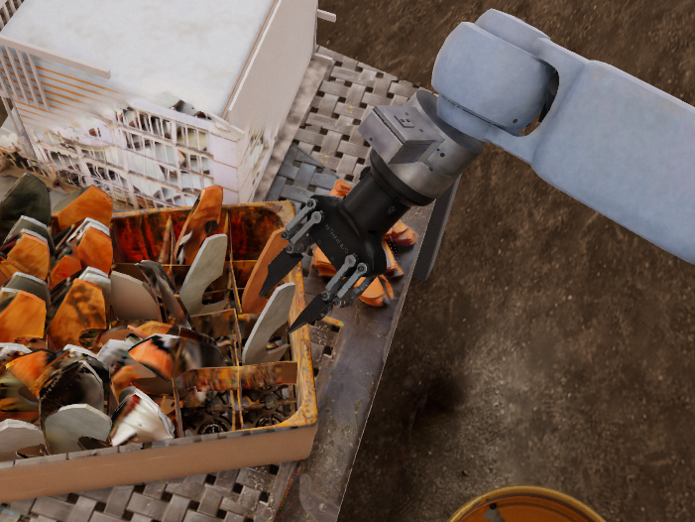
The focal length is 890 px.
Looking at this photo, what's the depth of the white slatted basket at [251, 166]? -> 113.2 centimetres
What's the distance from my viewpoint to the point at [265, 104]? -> 110.1 centimetres
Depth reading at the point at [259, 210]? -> 107.2 centimetres
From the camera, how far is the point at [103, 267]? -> 99.8 centimetres
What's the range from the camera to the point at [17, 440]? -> 87.8 centimetres
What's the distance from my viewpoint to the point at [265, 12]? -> 104.2 centimetres
